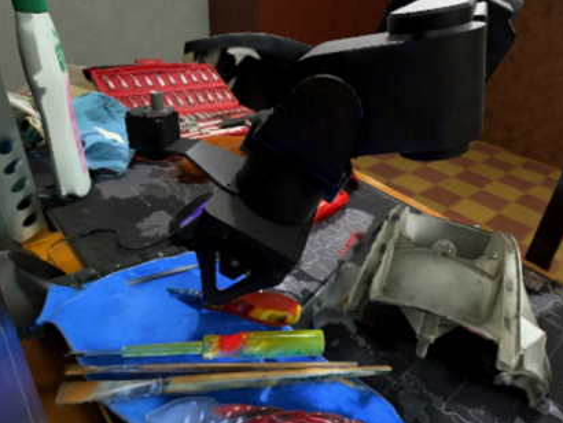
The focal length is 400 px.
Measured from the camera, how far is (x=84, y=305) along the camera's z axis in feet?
1.07

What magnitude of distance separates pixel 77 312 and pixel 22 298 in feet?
0.12

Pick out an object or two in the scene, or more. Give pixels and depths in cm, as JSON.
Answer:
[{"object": "red socket set case", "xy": [199, 88], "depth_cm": 84.3}, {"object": "yellow handled screwdriver", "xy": [300, 339], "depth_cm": 30.0}, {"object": "white bottle", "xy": [65, 176], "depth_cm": 52.6}]

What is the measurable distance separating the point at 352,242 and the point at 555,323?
233mm

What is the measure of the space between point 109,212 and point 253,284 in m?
0.31

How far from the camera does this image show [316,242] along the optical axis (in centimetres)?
48.5

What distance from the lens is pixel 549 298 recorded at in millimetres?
409

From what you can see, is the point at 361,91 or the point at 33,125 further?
the point at 33,125

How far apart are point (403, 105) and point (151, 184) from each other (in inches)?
18.05

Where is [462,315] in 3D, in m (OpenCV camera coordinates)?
(0.162, 0.093, 0.341)

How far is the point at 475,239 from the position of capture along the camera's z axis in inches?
16.38

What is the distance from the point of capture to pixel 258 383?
0.28 metres

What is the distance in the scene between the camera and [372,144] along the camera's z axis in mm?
217

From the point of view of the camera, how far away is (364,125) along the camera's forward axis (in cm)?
21.3

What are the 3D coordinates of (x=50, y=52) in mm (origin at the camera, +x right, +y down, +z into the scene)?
(-241, -167, 461)

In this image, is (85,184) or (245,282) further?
(85,184)

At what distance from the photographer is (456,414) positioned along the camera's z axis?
29.4cm

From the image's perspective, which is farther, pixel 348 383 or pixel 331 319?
pixel 331 319
